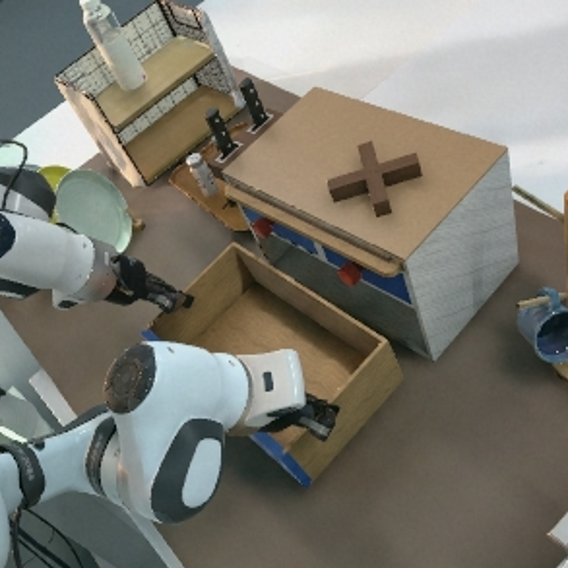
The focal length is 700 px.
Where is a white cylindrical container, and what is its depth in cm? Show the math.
Location: (132, 72)
Edges: (93, 9), (137, 86)
Span in pixels = sqrt((137 - 93)**2 + (86 - 9)**2) = 89 px
Actual span ~ 17.5 cm
Distance = focal length * actual span / span in pixels = 700 * 17.5 / 89 = 137.6 cm
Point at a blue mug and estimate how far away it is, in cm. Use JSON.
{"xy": [537, 322], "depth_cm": 92.1}
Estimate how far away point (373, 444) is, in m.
1.01
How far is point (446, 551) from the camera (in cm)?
89.3
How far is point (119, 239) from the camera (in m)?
1.43
